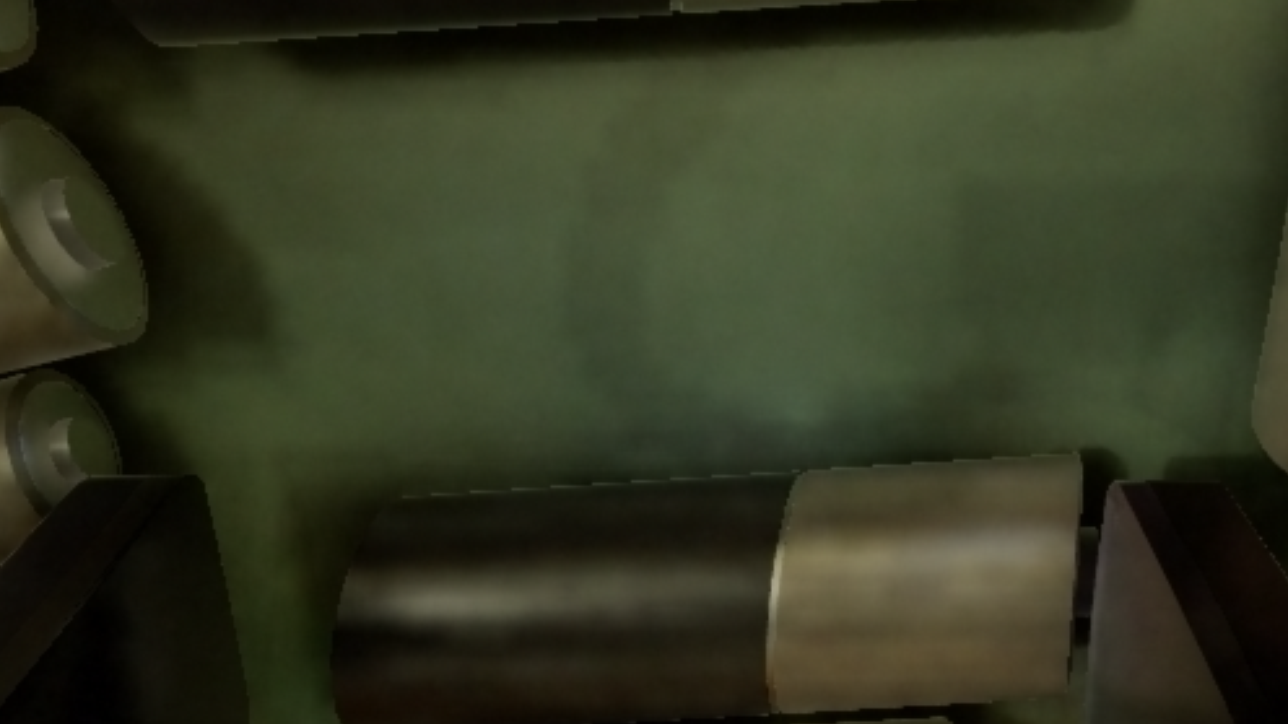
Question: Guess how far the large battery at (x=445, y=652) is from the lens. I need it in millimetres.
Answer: 74 mm.

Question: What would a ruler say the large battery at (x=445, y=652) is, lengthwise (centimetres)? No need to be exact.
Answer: 5 cm.

